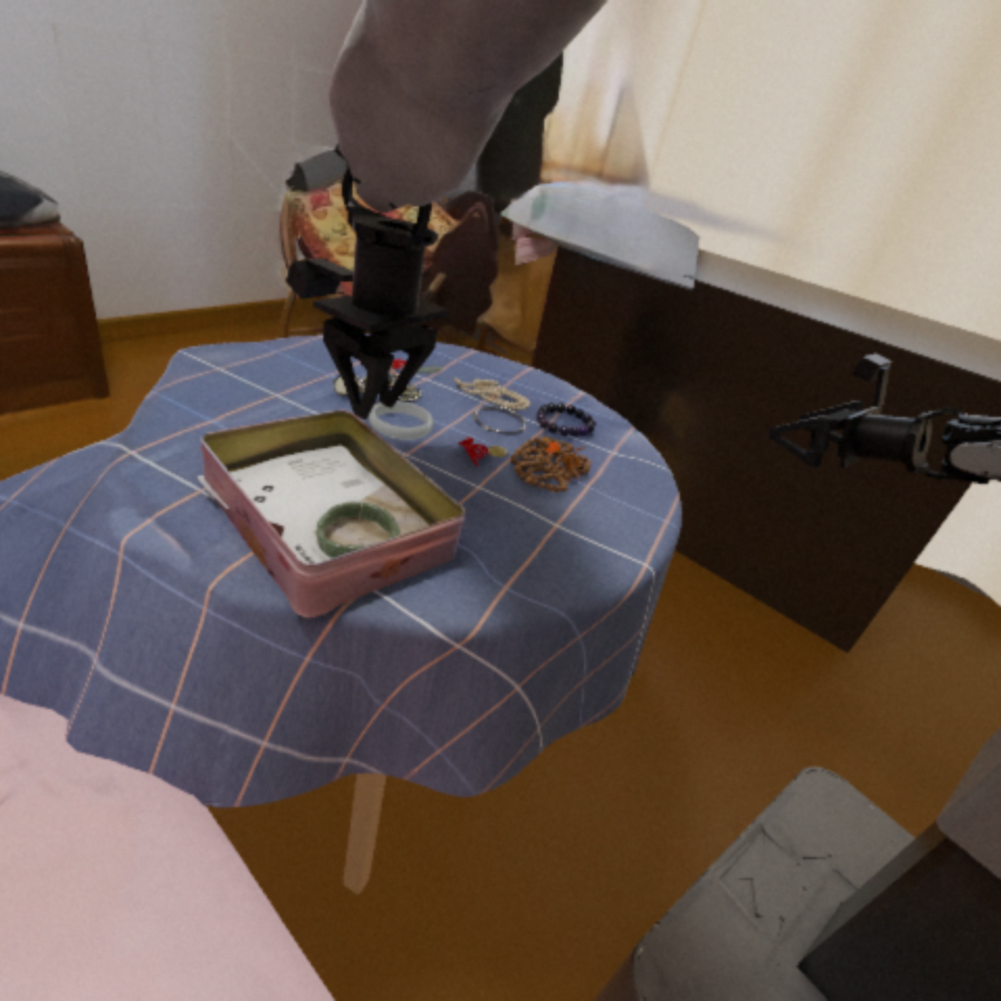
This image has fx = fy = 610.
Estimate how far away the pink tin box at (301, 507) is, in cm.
53.4
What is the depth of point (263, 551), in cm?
47.3
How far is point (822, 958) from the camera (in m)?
0.677
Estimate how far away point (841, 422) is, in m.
0.778
